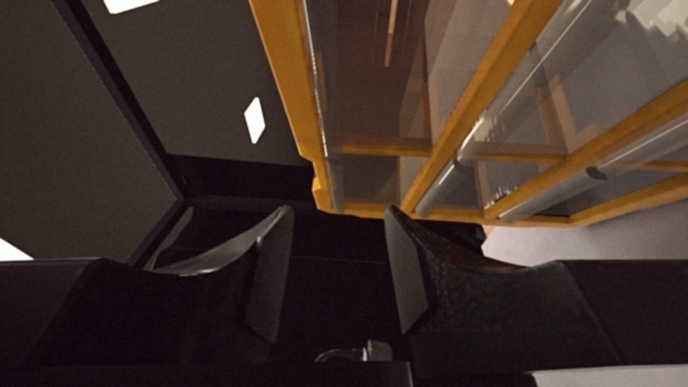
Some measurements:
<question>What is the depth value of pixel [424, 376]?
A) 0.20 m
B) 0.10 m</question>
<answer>B) 0.10 m</answer>
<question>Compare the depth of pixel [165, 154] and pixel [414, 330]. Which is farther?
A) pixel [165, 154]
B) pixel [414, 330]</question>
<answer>A) pixel [165, 154]</answer>
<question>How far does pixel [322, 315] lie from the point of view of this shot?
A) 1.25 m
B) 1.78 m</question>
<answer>A) 1.25 m</answer>
